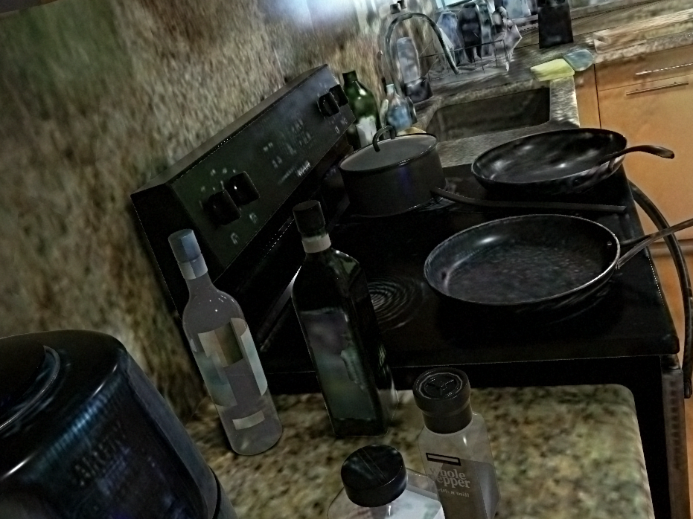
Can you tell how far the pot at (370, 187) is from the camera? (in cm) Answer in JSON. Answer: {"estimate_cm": 132.9}
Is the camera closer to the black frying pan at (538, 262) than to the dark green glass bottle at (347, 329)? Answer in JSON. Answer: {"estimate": false}
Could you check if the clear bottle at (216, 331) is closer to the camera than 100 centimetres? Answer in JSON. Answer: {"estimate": true}
